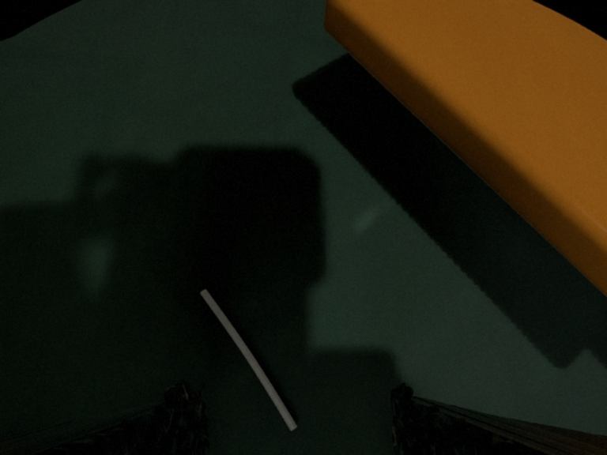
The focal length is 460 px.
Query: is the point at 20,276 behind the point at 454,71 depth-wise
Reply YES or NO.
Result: YES
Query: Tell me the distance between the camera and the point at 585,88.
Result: It's roughly 9.8 cm from the lens.
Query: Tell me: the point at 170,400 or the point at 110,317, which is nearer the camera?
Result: Closer: the point at 170,400
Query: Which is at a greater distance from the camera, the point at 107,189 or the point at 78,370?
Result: The point at 107,189 lies farther out.
